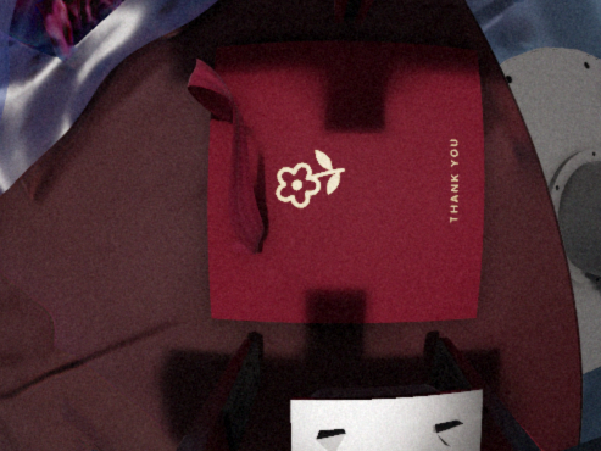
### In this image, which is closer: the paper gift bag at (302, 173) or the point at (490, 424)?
The point at (490, 424) is the nearer one.

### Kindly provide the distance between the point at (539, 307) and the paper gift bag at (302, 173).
I get 146 mm.

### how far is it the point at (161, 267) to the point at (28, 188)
Best guess: 114 mm.

